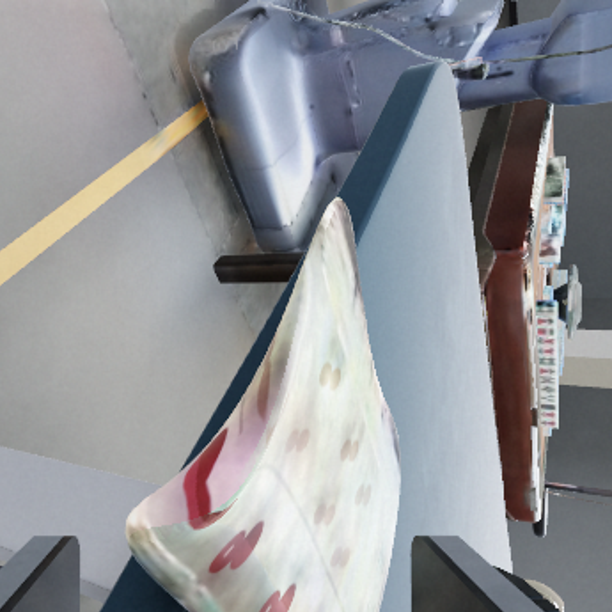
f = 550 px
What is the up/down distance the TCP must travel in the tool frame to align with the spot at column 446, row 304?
6.8 centimeters up.
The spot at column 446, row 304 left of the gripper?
No.
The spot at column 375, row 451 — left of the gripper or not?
No.
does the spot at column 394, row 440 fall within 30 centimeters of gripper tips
Yes.
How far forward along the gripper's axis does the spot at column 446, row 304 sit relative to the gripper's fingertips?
33.4 centimeters.
